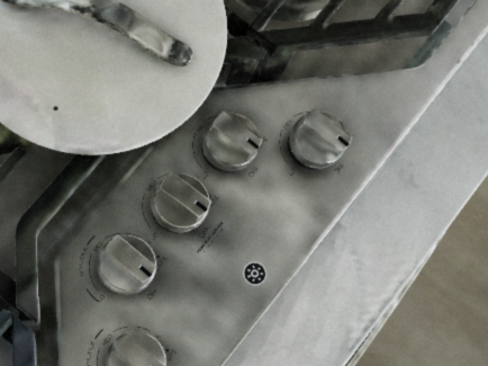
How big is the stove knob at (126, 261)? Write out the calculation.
Actual size ~ 4.4 cm
Opposite edges: (126, 234), (126, 294)
Size in pixels = 294 - 234 = 60 px
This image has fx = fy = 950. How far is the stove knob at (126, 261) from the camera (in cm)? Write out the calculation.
Distance from the camera = focal length * actual size / size in pixels = 950 * 4.4 / 60 = 69.7 cm
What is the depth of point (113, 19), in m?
0.678
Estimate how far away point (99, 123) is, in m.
0.687
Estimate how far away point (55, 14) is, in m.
0.706
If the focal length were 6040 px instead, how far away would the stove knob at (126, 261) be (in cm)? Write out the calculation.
Distance from the camera = focal length * actual size / size in pixels = 6040 * 4.4 / 60 = 442.9 cm
